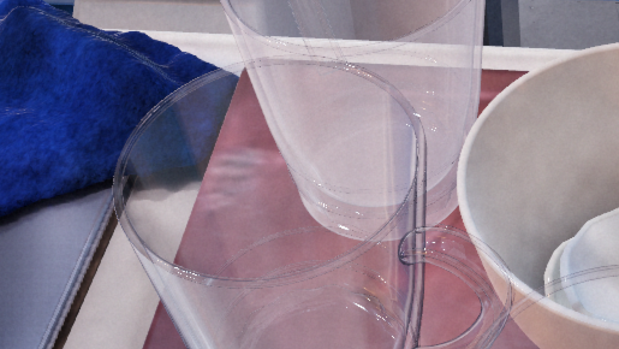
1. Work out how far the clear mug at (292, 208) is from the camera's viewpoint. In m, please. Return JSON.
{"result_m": 0.415}
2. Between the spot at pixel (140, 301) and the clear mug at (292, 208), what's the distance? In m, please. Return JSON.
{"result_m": 0.098}
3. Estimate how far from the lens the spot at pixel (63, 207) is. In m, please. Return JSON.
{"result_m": 0.517}
